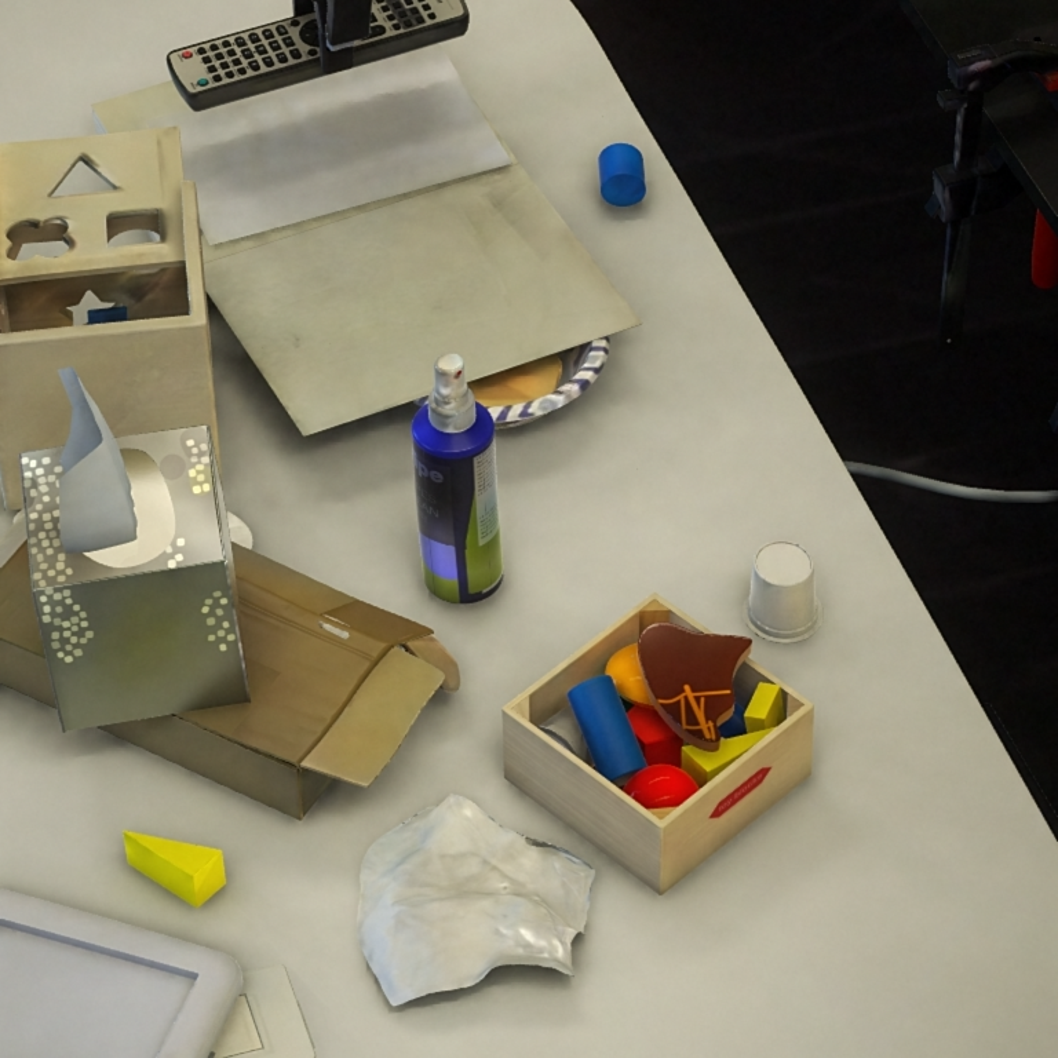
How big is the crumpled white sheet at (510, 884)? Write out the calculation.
Physical span: about 14.0 cm
Endpoints: (358, 910), (594, 871)
Span in the image = sqrt((594 - 358)^2 + (910 - 871)^2) = 239 px
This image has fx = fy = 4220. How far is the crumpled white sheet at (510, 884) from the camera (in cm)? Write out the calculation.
Depth = focal length * physical span / span in the image = 4220 * 14.0 / 239 = 247.2 cm
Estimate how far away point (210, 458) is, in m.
2.499
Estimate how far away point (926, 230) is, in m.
3.987
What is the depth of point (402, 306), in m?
2.759
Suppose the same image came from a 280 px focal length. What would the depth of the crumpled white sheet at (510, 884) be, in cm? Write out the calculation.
Depth = focal length * physical span / span in the image = 280 * 14.0 / 239 = 16.4 cm
